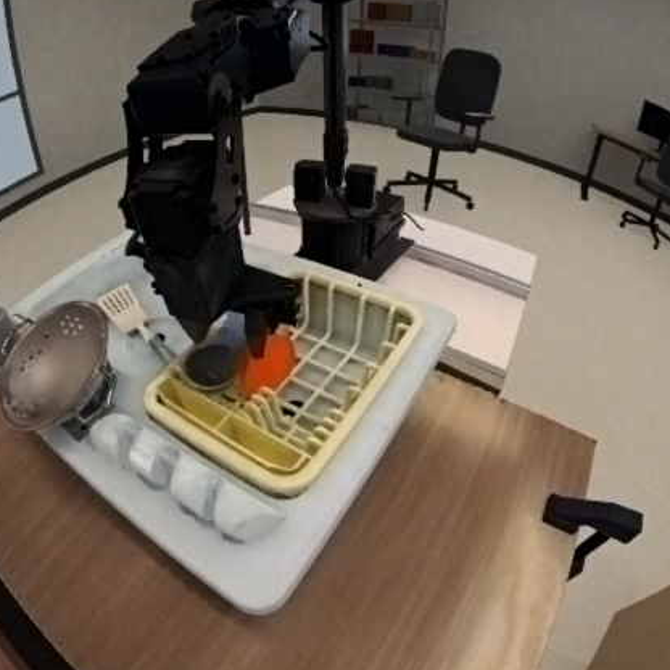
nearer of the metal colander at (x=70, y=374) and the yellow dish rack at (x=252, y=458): the yellow dish rack
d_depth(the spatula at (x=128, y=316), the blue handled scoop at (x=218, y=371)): 13.3 centimeters
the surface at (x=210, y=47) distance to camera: 14.0 centimeters
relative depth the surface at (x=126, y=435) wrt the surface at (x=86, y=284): -18.2 centimeters
